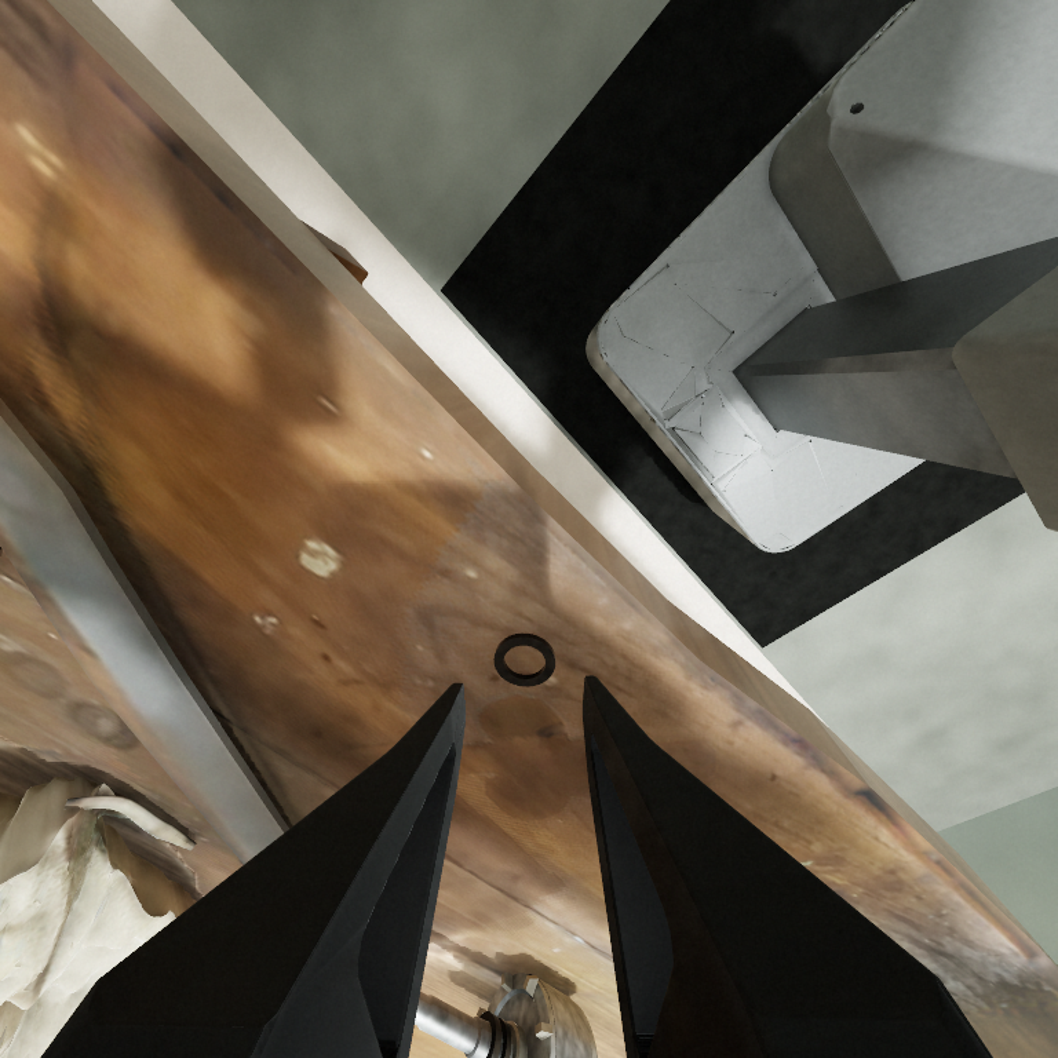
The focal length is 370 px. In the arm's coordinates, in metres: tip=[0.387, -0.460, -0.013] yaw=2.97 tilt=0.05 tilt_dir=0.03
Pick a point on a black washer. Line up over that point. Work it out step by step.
Black washer: pixel (503, 646)
Spot straight below the gripper: (527, 660)
Gap right in the picture ≈ -0.007 m
Gap up in the picture ≈ 0.007 m
Picture right, in the arm's axes = (cos(yaw), sin(yaw)) = (cos(2.97), sin(2.97)) = (-0.985, 0.171)
Picture up, in the arm's axes = (-sin(yaw), cos(yaw)) = (-0.171, -0.985)
Move = gap right × picture right + gap up × picture up = -0.007 × (-0.985, 0.171) + 0.007 × (-0.171, -0.985) = (0.006, -0.008) m
Goal = tip + move = (0.387, -0.460) + (0.006, -0.008) = (0.393, -0.468) m
Length of the move = √(0.006² + (-0.008)²) = 0.010 m
Lined up to begin with (within 0.02 m)? 0.010 < 0.02, so yes
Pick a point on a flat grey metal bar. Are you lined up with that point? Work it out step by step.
Flat grey metal bar: pixel (193, 751)
Spot straight below the gripper: (527, 660)
Gap right in the picture ≈ -0.125 m
Gap up in the picture ≈ -0.046 m
Picture right, in the arm's axes = (cos(yaw), sin(yaw)) = (cos(2.97), sin(2.97)) = (-0.985, 0.171)
Picture up, in the arm's axes = (-sin(yaw), cos(yaw)) = (-0.171, -0.985)
Move = gap right × picture right + gap up × picture up = -0.125 × (-0.985, 0.171) + (-0.046) × (-0.171, -0.985) = (0.131, 0.024) m
Goal = tip + move = (0.387, -0.460) + (0.131, 0.024) = (0.518, -0.436) m
Length of the move = √(0.131² + 0.024²) = 0.133 m
Lined up (within 0.02 m)? 0.133 ≥ 0.02, so no
